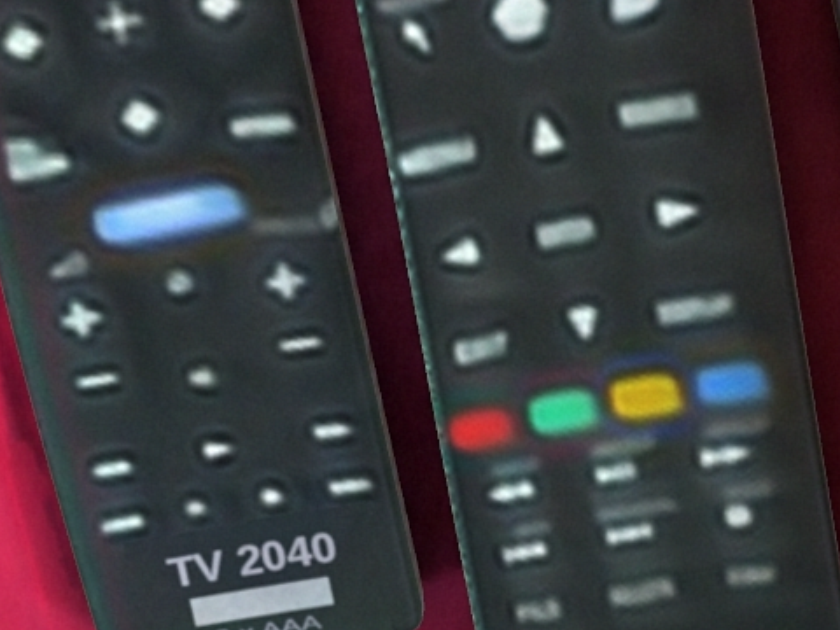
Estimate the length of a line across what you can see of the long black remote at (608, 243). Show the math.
Physical size ≈ 4.5 cm
Edges: (409, 275), (785, 215)
Size in pixels = √((785 − 409)² + (275 − 215)²) = 381 px
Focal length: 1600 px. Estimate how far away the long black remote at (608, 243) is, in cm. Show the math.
Depth = focal length × physical size ÷ size in pixels = 1600 × 4.5 ÷ 381 = 18.9 cm
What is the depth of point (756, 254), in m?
0.190
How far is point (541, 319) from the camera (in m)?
0.192
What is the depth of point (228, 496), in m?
0.202
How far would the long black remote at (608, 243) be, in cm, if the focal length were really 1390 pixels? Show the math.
Depth = focal length × physical size ÷ size in pixels = 1390 × 4.5 ÷ 381 = 16.4 cm
